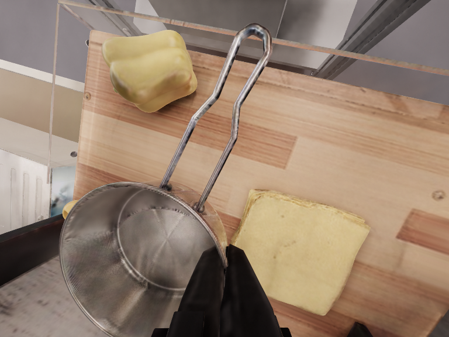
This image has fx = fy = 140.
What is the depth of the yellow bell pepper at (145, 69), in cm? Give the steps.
True size ~ 5.7 cm
Endpoints: (111, 81), (189, 55)
Size in the image = sqrt((189 - 111)**2 + (81 - 55)**2) = 82 px
Depth = focal length * true size / size in the image = 140 * 5.7 / 82 = 9.7 cm
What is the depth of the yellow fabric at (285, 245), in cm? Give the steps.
True size ~ 10.6 cm
Endpoints: (237, 227), (350, 270)
Size in the image = sqrt((350 - 237)**2 + (270 - 227)**2) = 121 px
Depth = focal length * true size / size in the image = 140 * 10.6 / 121 = 12.3 cm
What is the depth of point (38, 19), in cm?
72.0
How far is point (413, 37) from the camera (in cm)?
50.4
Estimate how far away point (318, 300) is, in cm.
12.8
